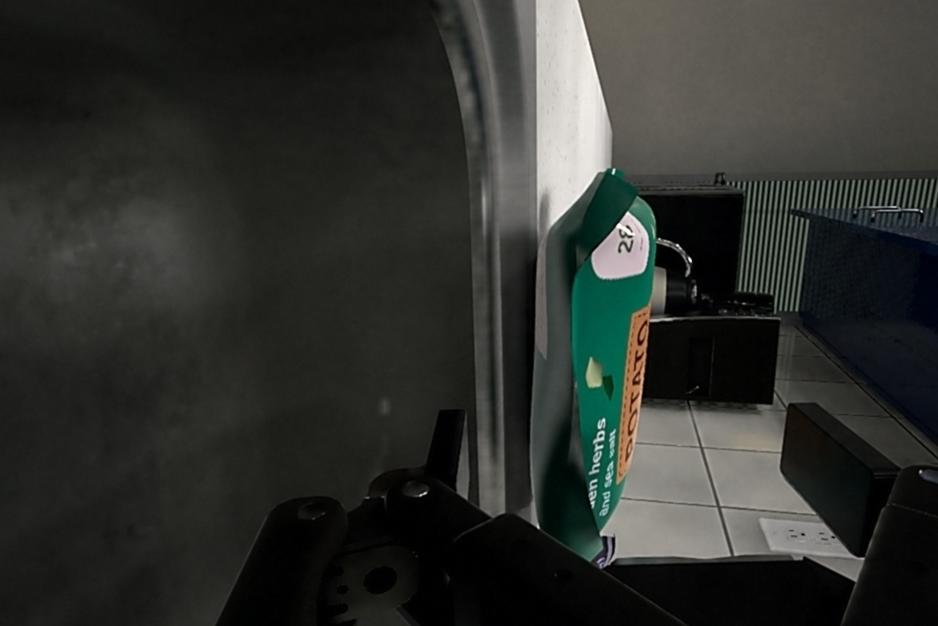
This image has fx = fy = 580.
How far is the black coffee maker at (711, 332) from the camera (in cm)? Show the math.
True size ≈ 23.9 cm
Endpoints: (708, 401), (714, 290)
Size in pixels = sqrt((714 - 708)^2 + (401 - 290)^2) = 111 px
Depth = focal length * true size / size in pixels = 580 * 23.9 / 111 = 124.9 cm
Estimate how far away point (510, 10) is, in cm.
17.1
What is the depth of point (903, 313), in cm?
121.5
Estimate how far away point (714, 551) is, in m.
0.79
